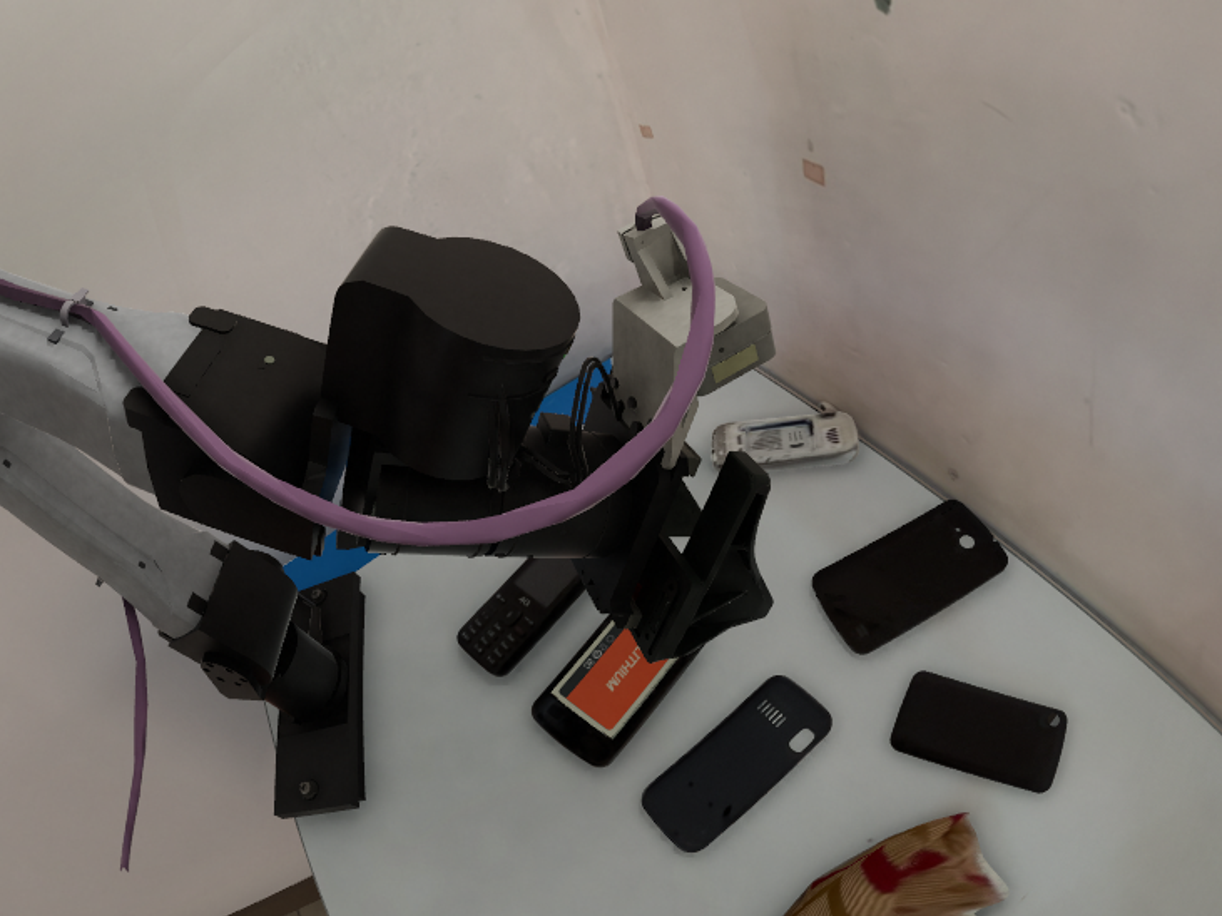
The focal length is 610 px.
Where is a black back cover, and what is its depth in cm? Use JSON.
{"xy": [863, 605], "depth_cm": 36.6}
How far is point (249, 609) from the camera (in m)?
0.321
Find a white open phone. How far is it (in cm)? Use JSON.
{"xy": [838, 435], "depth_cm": 45.7}
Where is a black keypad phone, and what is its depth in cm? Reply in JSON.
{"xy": [529, 592], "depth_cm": 43.5}
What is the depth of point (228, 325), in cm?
20.8
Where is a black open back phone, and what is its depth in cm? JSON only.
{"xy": [567, 719], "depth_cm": 36.3}
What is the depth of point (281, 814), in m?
0.342
